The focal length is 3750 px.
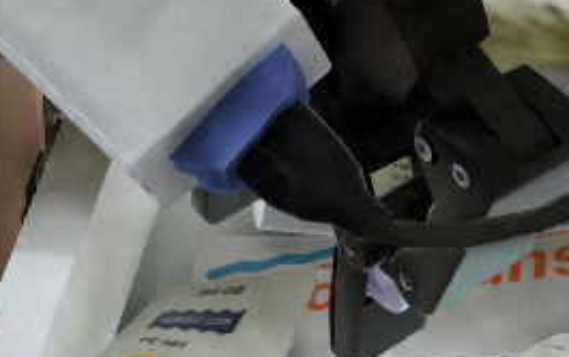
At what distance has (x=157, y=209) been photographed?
100.9 cm

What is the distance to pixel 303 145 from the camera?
1.983 ft

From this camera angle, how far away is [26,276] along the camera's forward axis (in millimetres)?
909

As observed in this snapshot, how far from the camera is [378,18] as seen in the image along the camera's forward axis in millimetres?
705

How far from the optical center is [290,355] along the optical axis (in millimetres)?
949

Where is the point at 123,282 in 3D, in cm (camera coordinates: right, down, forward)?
(-4.2, 2.7, 97.4)

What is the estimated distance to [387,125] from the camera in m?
0.742

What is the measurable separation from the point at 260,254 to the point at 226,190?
0.367m

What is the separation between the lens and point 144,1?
61.4 centimetres

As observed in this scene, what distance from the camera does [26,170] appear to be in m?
0.999

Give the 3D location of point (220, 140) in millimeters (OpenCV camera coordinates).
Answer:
(-10, -6, 605)

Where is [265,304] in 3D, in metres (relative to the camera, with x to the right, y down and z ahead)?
(-0.005, 0.032, 0.959)

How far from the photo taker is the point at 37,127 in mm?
989
